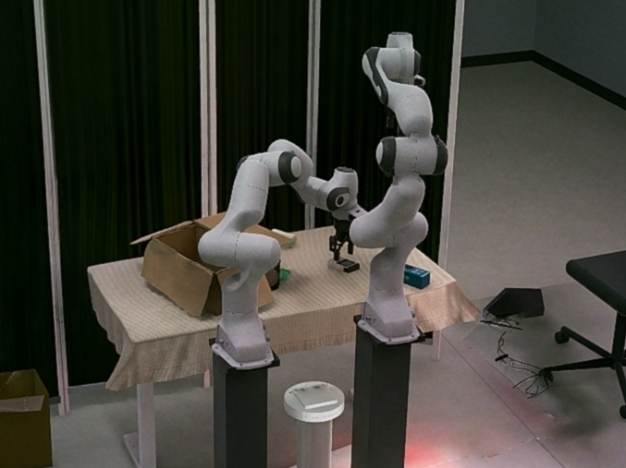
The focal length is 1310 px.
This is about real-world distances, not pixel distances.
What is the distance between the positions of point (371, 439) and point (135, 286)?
0.972m

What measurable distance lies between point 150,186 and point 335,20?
97.4 centimetres

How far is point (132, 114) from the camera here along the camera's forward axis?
478.7cm

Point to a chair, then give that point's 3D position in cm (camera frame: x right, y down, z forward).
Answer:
(624, 291), at (123.6, 22.7, 518.0)

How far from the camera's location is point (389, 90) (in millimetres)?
4023

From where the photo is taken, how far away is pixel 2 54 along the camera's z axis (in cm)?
450.0

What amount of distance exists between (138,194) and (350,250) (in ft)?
2.770

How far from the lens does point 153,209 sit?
16.310 ft

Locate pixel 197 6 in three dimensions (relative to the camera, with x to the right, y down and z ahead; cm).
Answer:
(-41.6, -82.2, 471.1)

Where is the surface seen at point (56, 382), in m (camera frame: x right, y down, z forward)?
(-0.995, 0.578, 5.089)

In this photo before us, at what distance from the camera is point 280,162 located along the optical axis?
4.128m

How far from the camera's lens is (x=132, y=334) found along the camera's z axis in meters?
4.241

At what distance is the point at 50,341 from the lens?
197.15 inches

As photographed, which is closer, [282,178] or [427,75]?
[282,178]

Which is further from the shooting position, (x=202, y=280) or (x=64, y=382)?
(x=64, y=382)

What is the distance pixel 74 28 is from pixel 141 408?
1363 mm

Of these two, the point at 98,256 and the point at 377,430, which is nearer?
the point at 377,430

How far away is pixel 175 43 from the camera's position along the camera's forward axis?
4.740 metres
